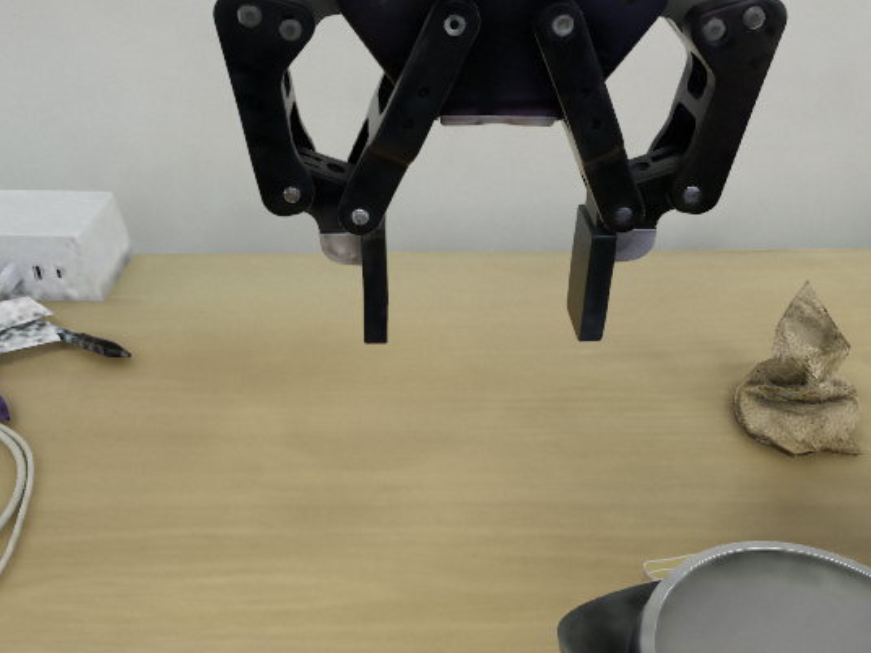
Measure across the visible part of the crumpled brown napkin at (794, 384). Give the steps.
Actual span ≈ 9.5 cm
Edges: (792, 300), (797, 456)
Apparent span = sqrt((797 - 792)^2 + (456 - 300)^2) = 156 px
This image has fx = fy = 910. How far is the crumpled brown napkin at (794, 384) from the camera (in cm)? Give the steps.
Distance = focal length * actual span / apparent span = 910 * 9.5 / 156 = 55.4 cm
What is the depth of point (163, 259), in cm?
75.7
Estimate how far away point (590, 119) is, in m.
0.23
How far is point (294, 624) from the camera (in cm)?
44.3
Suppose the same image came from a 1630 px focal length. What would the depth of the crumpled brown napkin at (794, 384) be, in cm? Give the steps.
Distance = focal length * actual span / apparent span = 1630 * 9.5 / 156 = 99.3 cm
